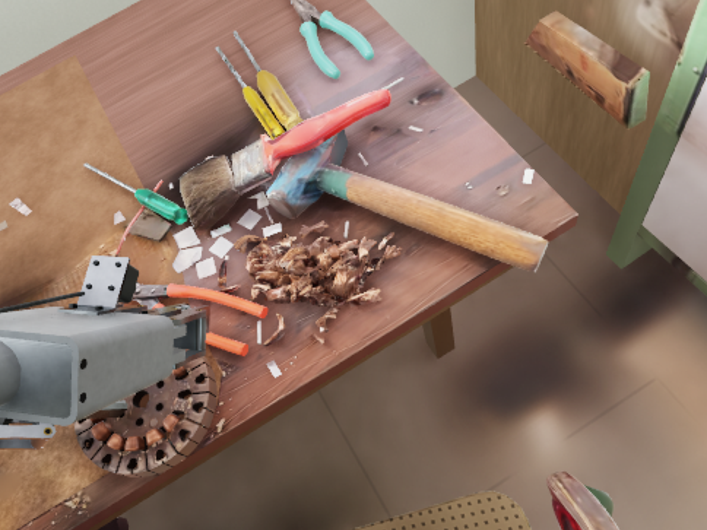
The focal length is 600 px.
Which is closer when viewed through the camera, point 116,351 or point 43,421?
point 43,421

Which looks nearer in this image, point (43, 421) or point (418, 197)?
point (43, 421)

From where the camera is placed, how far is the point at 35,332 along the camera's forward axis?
298mm

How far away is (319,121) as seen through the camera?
24.04 inches

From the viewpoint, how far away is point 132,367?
0.337 m

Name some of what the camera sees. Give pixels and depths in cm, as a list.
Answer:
- yellow handled screwdriver (273, 89): 68.1 cm
- green handled screwdriver (145, 196): 65.1 cm
- hammer (297, 183): 59.6 cm
- red handled paint brush (216, 178): 62.3 cm

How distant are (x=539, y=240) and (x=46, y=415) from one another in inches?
15.97

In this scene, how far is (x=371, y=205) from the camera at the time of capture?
584 mm

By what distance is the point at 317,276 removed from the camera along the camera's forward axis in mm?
575

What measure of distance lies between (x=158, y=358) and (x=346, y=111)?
0.340m

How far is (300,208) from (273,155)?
6.0 cm

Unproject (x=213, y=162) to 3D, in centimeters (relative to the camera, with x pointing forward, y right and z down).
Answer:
(63.1, -14.6, -10.7)

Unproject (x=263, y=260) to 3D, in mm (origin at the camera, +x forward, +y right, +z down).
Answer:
(601, -89, -4)

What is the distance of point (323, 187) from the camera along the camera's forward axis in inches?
23.79

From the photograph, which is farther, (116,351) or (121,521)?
(121,521)

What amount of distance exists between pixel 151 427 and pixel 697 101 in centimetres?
84.2

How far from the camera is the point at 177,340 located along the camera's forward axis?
17.26 inches

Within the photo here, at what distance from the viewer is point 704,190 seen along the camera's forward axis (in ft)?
3.137
